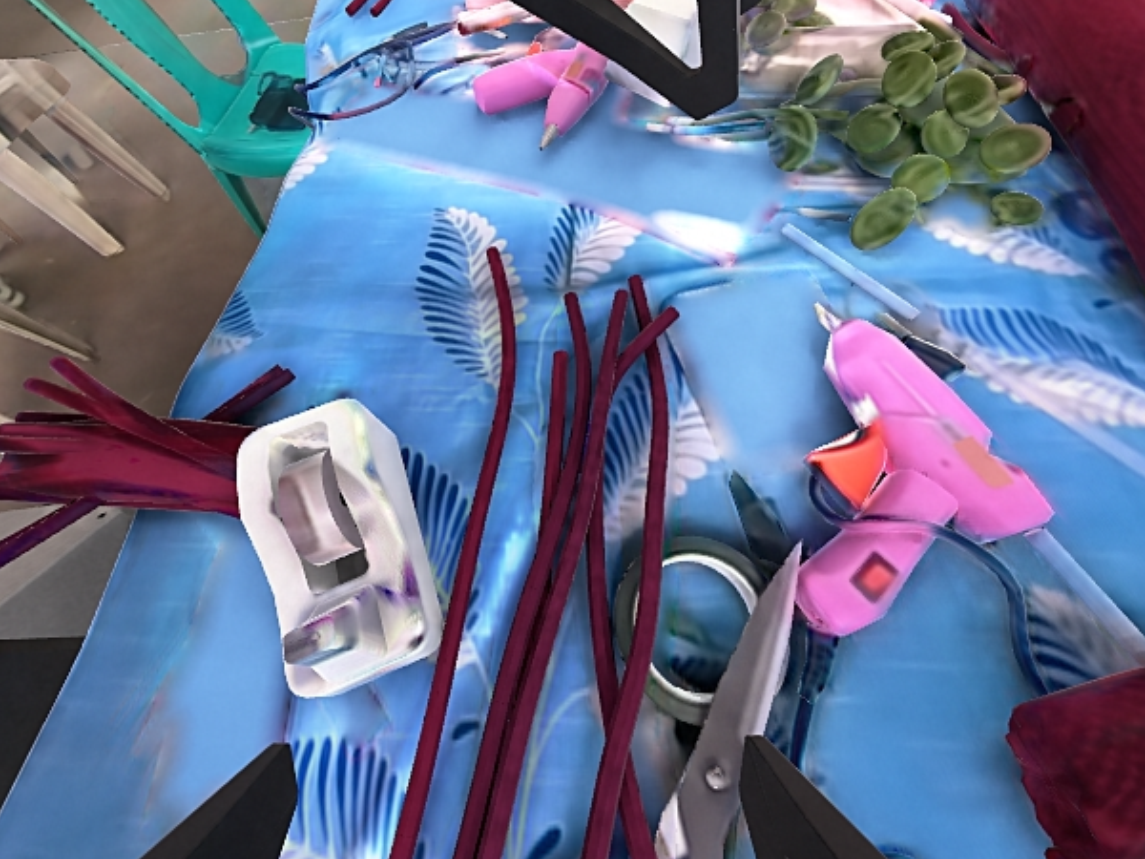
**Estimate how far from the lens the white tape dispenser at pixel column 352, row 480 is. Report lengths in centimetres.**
17.0 cm

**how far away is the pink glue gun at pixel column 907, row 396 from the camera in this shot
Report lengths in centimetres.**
18.6 cm

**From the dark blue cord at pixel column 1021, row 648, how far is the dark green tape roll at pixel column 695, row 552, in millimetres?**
114 mm

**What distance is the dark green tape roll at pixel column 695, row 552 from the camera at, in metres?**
0.176 m

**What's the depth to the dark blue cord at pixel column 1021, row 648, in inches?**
6.3 in

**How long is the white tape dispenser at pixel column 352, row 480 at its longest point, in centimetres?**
10.1 cm

